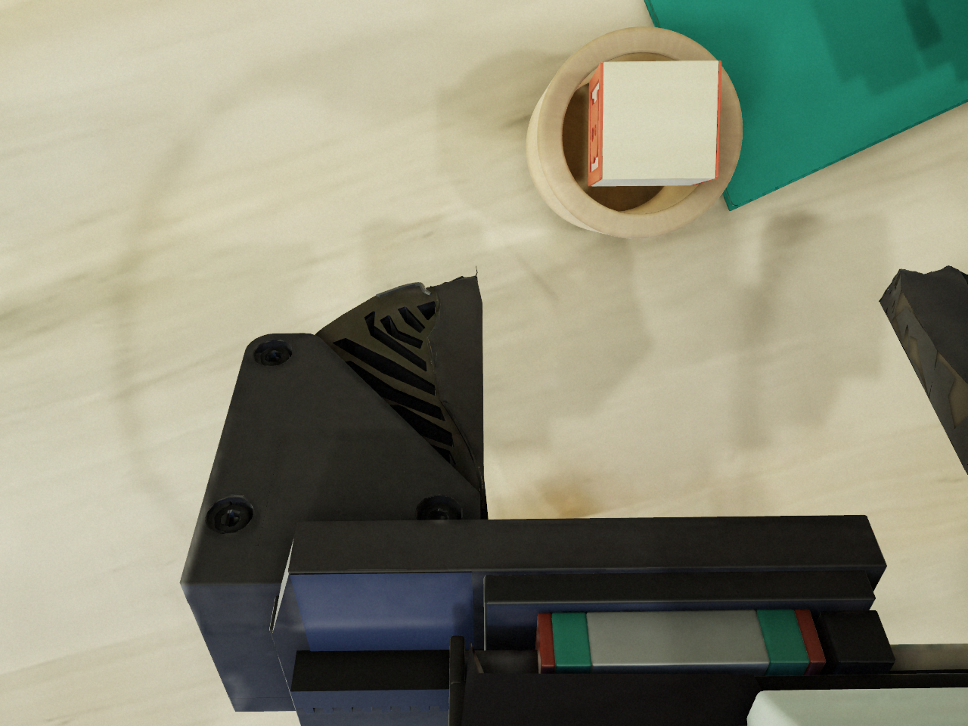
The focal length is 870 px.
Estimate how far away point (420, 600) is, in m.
0.106
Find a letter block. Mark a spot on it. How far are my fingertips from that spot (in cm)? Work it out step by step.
Where the fingertips would meet: pixel (685, 268), depth ≈ 20.0 cm
Letter block: pixel (626, 122), depth ≈ 22.0 cm
Forward = object depth - fingertip depth = 22.0 - 20.0 = 2.0 cm
Right of the fingertips ≈ -1.0 cm
Down from the fingertips ≈ -3.9 cm
Distance = √(forward² + right² + down²) = √(2.0² + (-1.0)² + (-3.9)²) = 4.5 cm
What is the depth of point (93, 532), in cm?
32.7
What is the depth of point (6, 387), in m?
0.317
